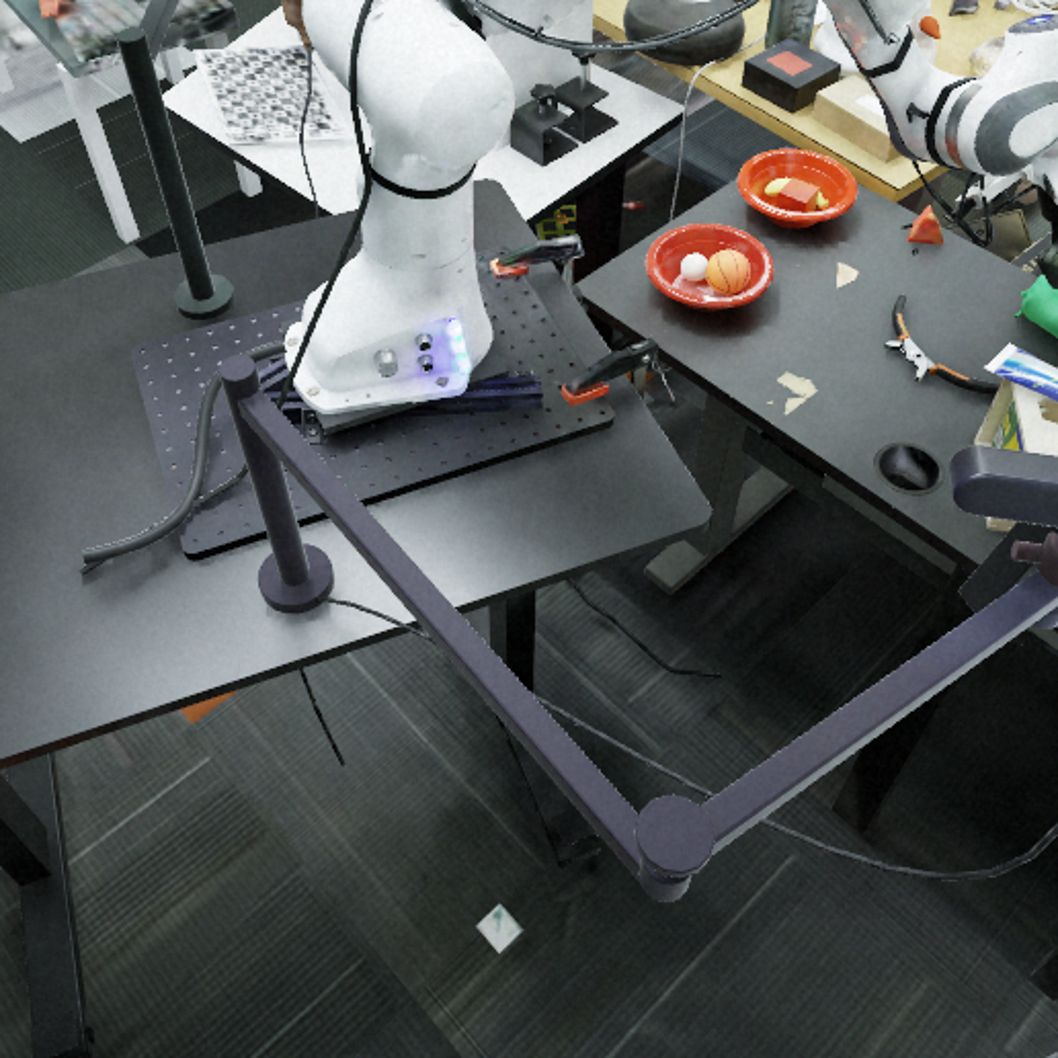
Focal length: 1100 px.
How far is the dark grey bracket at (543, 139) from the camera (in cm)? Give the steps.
True span ≈ 11.3 cm
Edge pixels: (524, 102), (554, 161)
Span in pixels = sqrt((554 - 524)^2 + (161 - 102)^2) = 66 px
Distance = focal length * true span / span in pixels = 1100 * 11.3 / 66 = 188.3 cm
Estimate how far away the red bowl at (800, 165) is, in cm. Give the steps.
True span ≈ 17.5 cm
Edge pixels: (738, 188), (857, 188)
Span in pixels = 857 - 738 = 119 px
Distance = focal length * true span / span in pixels = 1100 * 17.5 / 119 = 161.8 cm
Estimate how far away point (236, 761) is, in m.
1.904
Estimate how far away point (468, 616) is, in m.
2.003
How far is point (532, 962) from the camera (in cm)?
168.3
